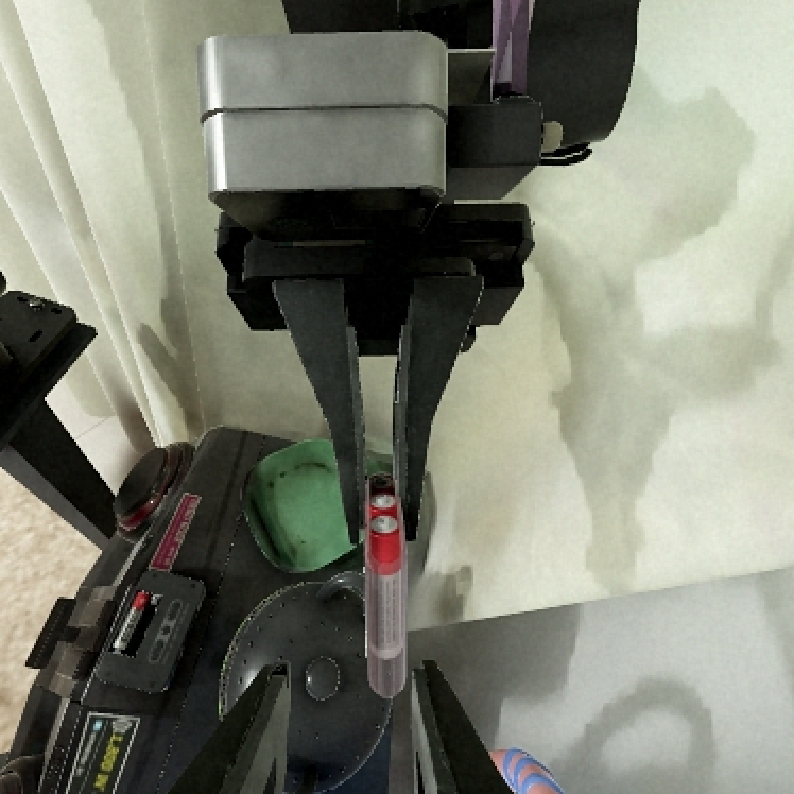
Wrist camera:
> What direction, left or right, puts the gripper in line with the dark grey box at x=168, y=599?
(A) right
(B) left
B
> Q: in the tool frame, how should the end effector translate to align with the surface at x=347, y=508?
0.003 m left, 0.014 m up.
> find the forward offset of the dark grey box from the fingertips along the gripper's axis
(A) 0.254 m
(B) 0.057 m
(C) 0.121 m
(D) 0.027 m
A
